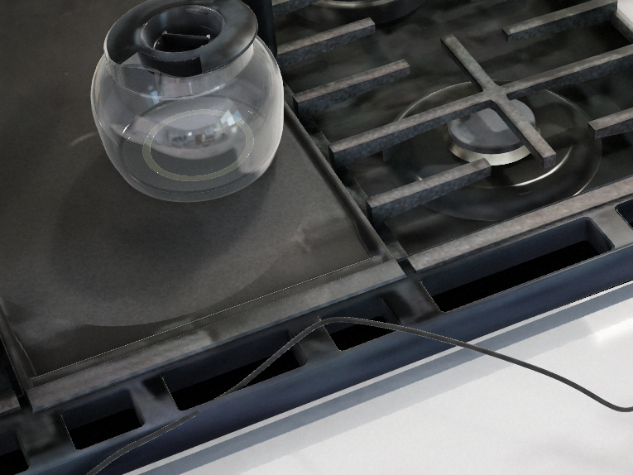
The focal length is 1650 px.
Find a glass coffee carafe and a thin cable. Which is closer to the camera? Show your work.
Glass coffee carafe: pixel (180, 85), depth ≈ 99.3 cm
Thin cable: pixel (531, 367), depth ≈ 88.8 cm
Comparison: 88.8 < 99.3
Answer: thin cable
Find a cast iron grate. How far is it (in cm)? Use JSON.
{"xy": [573, 72], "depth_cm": 113.0}
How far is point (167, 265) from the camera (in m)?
1.01
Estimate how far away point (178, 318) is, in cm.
97.8
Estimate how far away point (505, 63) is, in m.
1.22
